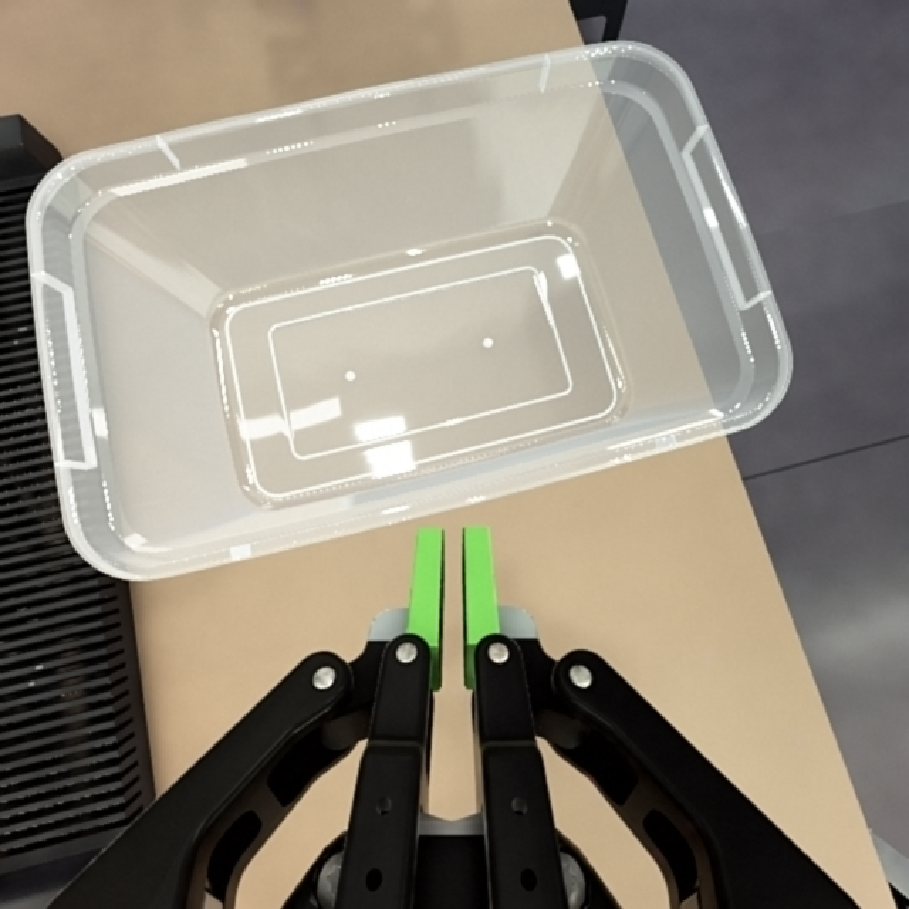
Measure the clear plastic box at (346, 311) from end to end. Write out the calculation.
Physical span ~ 34.4 cm
Edges: (42, 383), (745, 219)
Span in the image = sqrt((745 - 42)**2 + (383 - 219)**2) = 722 px
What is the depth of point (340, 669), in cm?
9.4
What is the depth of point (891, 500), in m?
1.19
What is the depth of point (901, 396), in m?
1.24
